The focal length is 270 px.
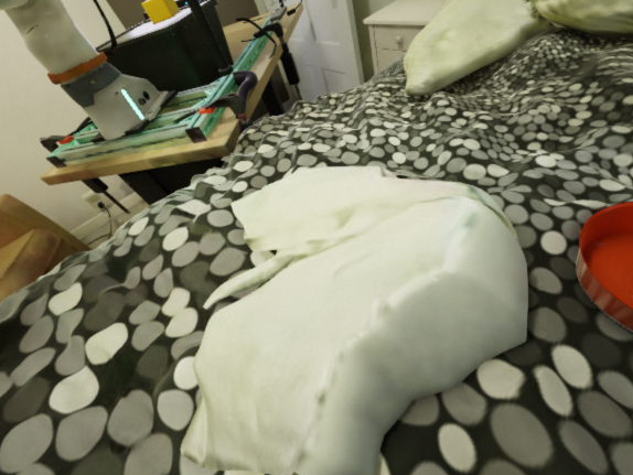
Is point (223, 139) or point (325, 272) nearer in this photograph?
point (325, 272)

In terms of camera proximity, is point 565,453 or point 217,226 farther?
point 217,226

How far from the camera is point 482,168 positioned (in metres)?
0.358

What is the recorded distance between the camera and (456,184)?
240mm

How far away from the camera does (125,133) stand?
65.2cm

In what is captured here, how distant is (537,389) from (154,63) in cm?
100.6

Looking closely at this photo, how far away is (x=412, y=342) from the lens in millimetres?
202

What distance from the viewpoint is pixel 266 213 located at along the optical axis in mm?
362

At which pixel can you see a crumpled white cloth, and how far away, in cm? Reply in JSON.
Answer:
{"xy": [376, 300], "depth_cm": 19.8}

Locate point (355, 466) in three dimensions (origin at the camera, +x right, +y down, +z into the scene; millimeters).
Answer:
(23, 138, 189)

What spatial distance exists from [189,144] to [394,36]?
0.981 m

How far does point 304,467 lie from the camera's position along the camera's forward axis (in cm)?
17.8

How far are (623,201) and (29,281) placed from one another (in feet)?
6.376

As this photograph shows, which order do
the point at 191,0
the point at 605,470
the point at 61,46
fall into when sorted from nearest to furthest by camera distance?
the point at 605,470
the point at 61,46
the point at 191,0

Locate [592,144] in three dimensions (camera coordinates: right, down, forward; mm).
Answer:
(347, -122, 343)

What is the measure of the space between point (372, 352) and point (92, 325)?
389 millimetres

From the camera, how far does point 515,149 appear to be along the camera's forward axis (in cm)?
39.0

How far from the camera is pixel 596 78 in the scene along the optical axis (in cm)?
39.1
